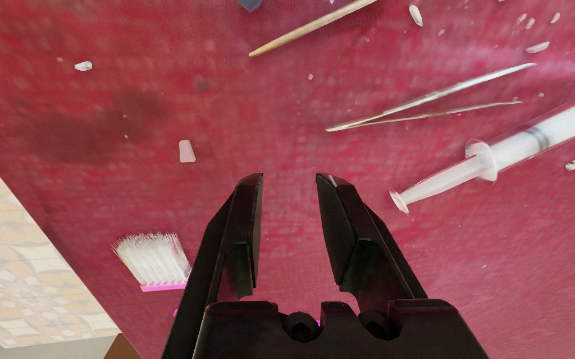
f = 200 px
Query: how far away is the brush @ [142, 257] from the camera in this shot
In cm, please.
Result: 16.7
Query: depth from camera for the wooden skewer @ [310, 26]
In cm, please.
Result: 10.4
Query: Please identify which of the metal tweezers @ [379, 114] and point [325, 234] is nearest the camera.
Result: point [325, 234]
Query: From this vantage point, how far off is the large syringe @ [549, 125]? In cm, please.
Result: 12.5
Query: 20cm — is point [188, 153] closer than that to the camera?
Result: Yes
